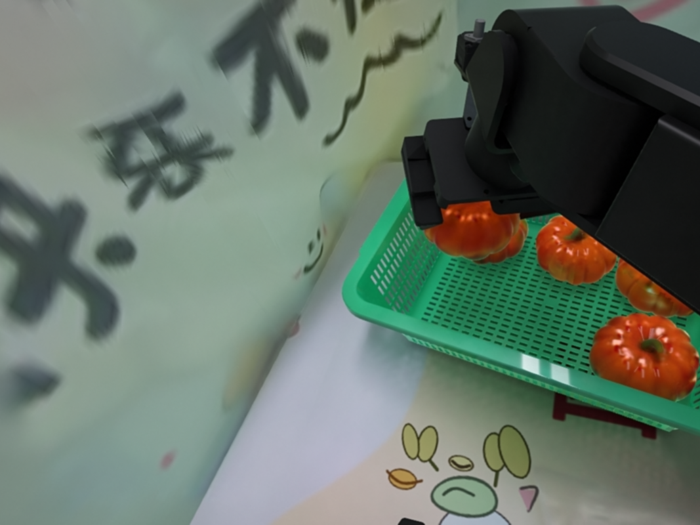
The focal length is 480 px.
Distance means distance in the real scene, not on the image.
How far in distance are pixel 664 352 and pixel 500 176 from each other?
0.233 meters

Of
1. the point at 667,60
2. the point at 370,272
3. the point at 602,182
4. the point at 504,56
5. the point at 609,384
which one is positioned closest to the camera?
the point at 667,60

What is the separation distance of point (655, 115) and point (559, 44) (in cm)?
5.6

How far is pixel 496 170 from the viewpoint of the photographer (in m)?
0.301

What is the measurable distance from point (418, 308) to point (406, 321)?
12.7cm

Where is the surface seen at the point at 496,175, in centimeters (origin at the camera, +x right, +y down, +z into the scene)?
(9.7, -5.6, 30.5)

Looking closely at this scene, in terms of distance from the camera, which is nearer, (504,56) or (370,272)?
(504,56)

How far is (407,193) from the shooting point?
51.6 cm

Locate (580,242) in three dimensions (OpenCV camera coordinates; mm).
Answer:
(240, -21, 480)

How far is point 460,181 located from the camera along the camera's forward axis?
31.6 cm

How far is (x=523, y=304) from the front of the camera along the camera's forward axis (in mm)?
510

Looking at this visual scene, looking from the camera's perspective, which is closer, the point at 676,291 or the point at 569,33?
the point at 676,291

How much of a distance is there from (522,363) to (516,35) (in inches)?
9.52

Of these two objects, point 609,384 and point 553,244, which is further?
point 553,244

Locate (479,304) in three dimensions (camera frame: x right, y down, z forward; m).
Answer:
(0.147, 0.047, 0.526)

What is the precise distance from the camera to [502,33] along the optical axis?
0.233 meters

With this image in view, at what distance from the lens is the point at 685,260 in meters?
0.178

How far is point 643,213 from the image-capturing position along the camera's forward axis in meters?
0.185

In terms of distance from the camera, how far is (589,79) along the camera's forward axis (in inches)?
7.37

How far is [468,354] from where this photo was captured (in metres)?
0.390

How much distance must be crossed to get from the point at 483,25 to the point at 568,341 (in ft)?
1.020

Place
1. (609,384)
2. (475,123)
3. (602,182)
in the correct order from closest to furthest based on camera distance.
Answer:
(602,182)
(475,123)
(609,384)

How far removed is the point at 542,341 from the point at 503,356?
0.421 ft
